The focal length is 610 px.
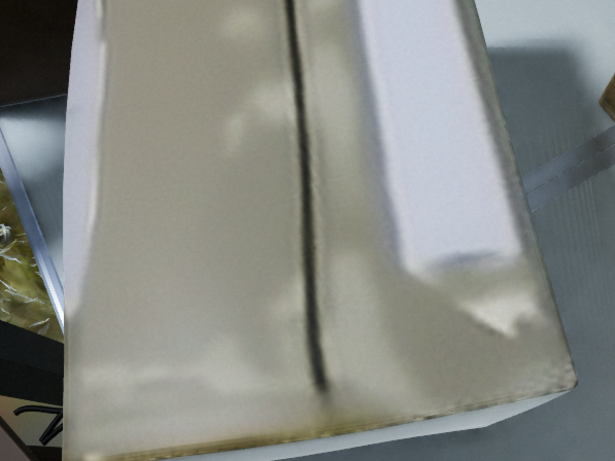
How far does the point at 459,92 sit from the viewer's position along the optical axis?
0.17 meters

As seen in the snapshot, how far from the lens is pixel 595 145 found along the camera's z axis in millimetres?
322

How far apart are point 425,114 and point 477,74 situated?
20mm

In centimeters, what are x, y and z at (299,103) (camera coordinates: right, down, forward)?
(-0.2, -3.8, 18.2)

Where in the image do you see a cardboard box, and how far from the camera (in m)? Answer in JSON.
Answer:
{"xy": [313, 284], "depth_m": 0.157}

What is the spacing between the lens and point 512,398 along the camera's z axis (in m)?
0.14

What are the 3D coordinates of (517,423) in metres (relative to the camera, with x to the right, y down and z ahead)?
(0.096, 0.089, 0.279)

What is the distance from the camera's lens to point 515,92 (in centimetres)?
34.0

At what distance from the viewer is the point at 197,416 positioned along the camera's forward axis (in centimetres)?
15.0

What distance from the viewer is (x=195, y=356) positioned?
0.510 feet

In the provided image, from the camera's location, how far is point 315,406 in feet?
0.47

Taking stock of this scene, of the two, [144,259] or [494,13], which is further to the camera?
[494,13]

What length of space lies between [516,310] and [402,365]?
3.2cm

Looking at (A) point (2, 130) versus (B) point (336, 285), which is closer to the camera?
(B) point (336, 285)

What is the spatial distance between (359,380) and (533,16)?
291mm

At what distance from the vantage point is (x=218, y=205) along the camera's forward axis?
17.3 cm

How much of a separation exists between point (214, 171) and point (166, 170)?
16 mm
